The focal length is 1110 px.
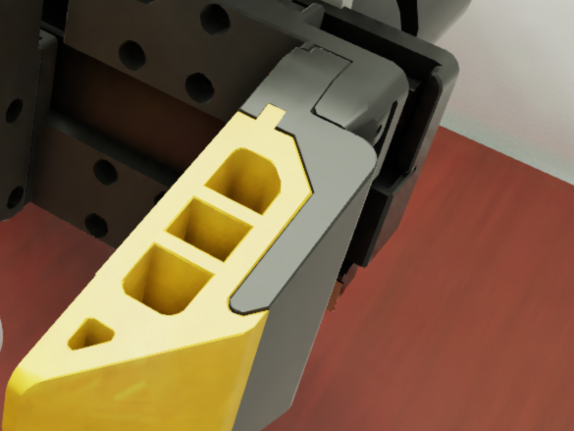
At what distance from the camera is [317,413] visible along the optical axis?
47.4 cm

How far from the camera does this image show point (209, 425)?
0.583ft

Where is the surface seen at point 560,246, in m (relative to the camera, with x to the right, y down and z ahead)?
(0.146, 0.017, 0.616)

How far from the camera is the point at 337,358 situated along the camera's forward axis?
50.4 cm

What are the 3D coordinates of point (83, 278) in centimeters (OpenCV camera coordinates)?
(-9.3, 2.9, 50.5)

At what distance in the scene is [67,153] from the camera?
0.795ft

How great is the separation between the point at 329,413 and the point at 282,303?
0.310 meters

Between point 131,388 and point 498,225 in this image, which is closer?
point 131,388

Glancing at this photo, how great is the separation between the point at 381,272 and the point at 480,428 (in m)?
0.101

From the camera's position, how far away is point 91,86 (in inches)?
9.28

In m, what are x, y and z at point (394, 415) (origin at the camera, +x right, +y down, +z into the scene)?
(0.046, 0.086, 0.485)

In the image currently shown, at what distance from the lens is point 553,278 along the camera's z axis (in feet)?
1.942

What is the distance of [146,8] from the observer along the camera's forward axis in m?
0.215

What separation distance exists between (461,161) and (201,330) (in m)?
0.511

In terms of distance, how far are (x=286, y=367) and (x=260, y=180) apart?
1.38 inches

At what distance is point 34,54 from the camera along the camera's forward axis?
8.90 inches

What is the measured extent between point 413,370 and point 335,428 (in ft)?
0.190

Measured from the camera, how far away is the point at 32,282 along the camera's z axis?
494mm

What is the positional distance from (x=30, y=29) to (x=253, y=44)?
1.86 inches

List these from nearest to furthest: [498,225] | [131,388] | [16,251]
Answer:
1. [131,388]
2. [16,251]
3. [498,225]

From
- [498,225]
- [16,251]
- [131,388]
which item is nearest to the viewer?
[131,388]

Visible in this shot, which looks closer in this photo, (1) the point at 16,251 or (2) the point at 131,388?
(2) the point at 131,388
